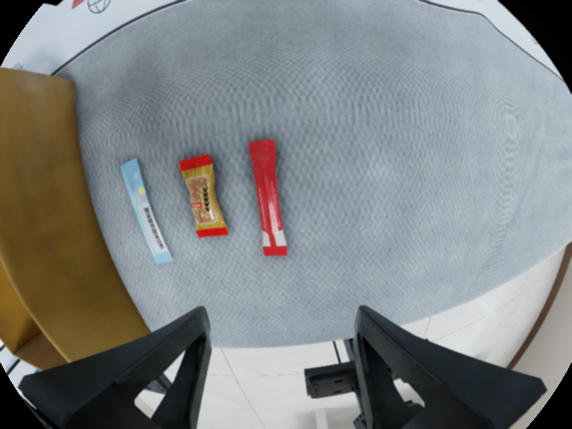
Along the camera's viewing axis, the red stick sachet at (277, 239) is 185 millimeters out.
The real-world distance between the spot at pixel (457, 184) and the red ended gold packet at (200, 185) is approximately 249 millimeters.
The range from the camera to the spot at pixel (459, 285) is 228 millimeters.
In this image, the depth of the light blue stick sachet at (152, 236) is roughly 182 millimeters.
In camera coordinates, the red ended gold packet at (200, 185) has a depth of 164 millimeters.
